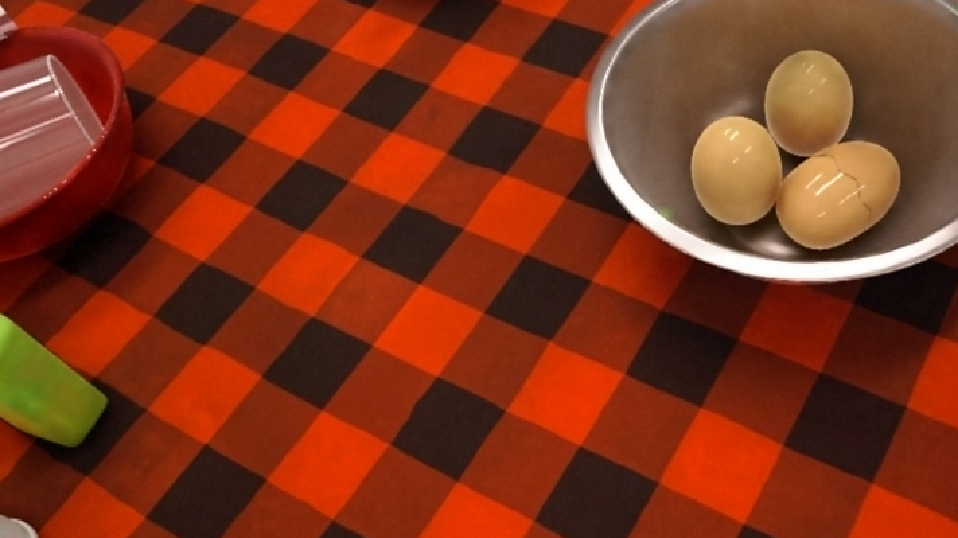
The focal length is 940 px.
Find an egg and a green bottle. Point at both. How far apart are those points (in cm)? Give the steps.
Egg: at (877, 170), depth ≈ 44.8 cm
Green bottle: at (51, 401), depth ≈ 44.1 cm
Gap in the image plane ≈ 40.3 cm
Depth gap = 44.8 − 44.1 = 0.7 cm
Total distance = √(gap in the image plane² + depth gap²) = √(40.3² + 0.7²) = 40.3 cm
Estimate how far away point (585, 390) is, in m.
0.448
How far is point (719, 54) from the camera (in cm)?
51.2
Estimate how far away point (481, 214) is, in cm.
51.8
